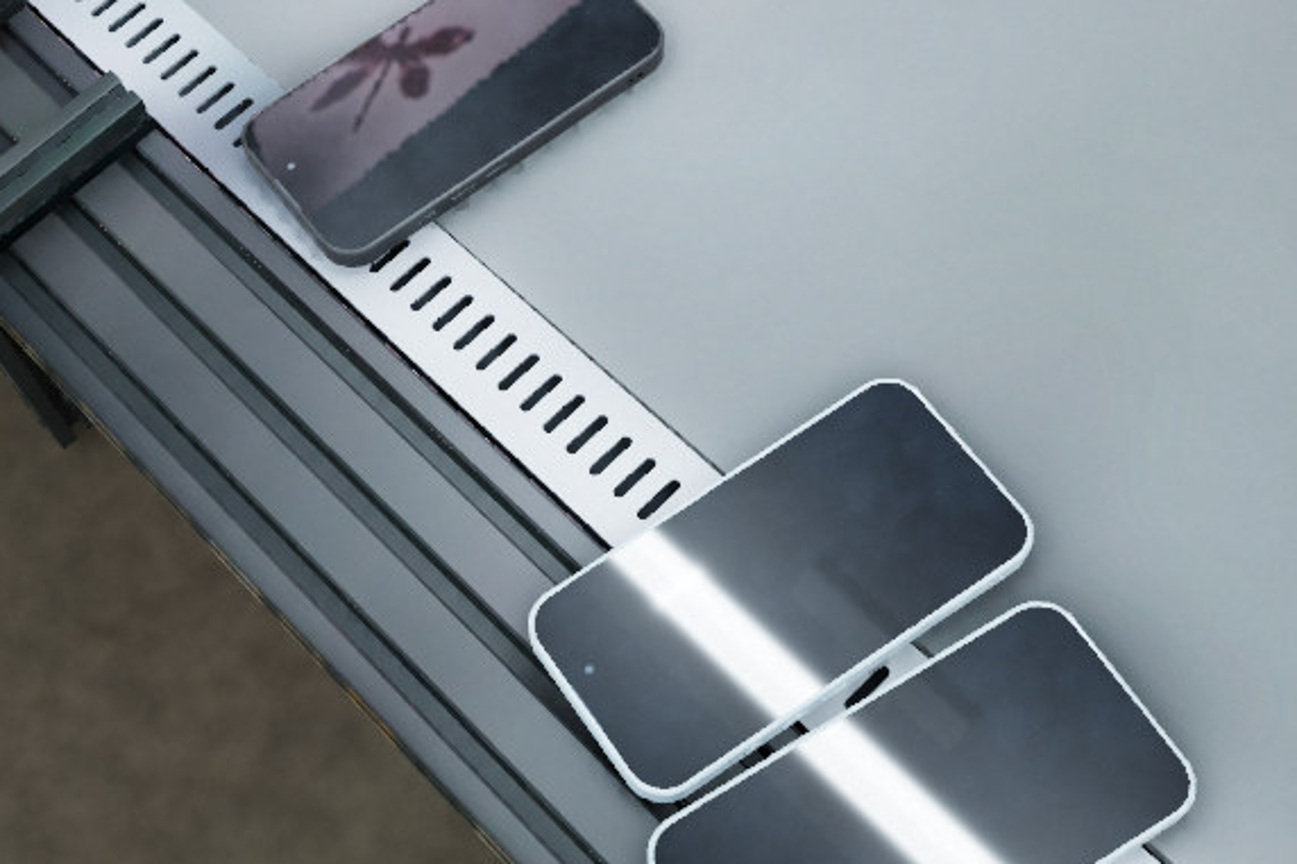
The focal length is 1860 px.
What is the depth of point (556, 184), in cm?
66.4
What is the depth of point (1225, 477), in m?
0.584
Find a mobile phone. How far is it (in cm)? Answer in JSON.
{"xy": [826, 577], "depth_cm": 57.5}
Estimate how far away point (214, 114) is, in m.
0.697
